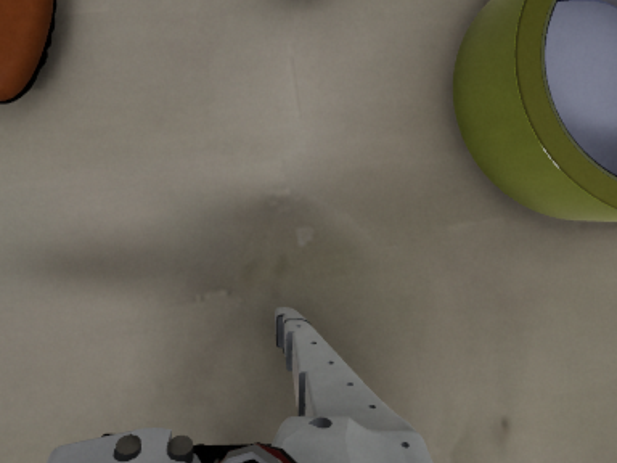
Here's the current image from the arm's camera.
To line up on the brown oval toy at 0,58, the camera view shows the gripper should go up.
For the tool tip to get to point 90,20, move it 5 centimeters to the left, 9 centimeters up and 6 centimeters forward.
With the gripper as reference, the brown oval toy at 0,58 sits to the left.
Measured from the camera, the brown oval toy at 0,58 is 18 centimeters away.
To grasp point 270,291, the jaws have to slide right.
